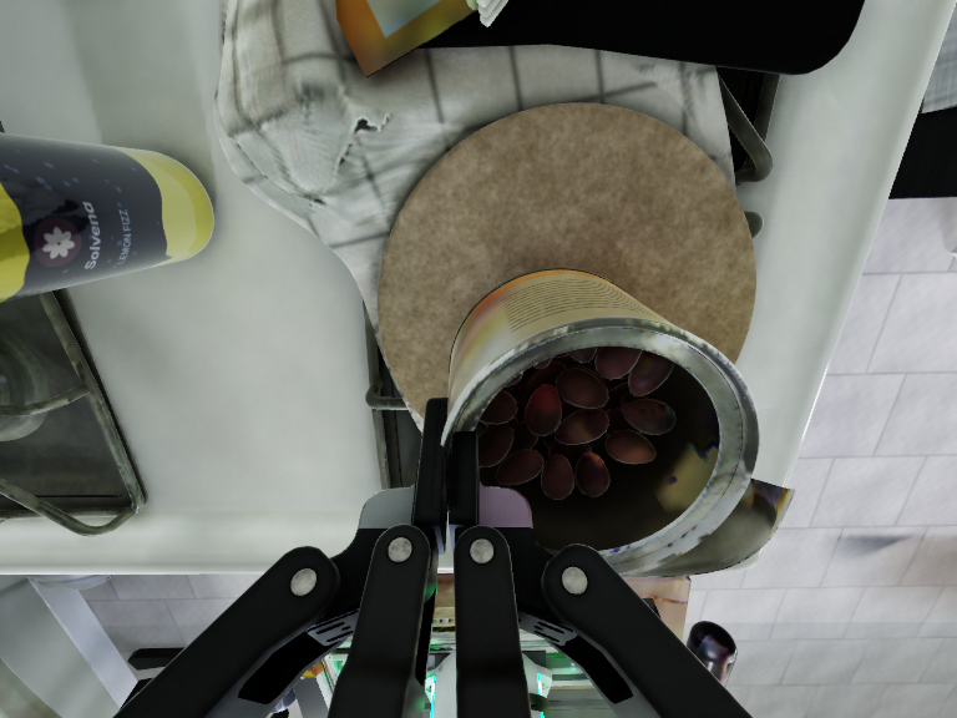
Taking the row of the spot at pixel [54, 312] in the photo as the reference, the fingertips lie below it.
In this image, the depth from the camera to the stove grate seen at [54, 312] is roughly 24.4 centimetres.
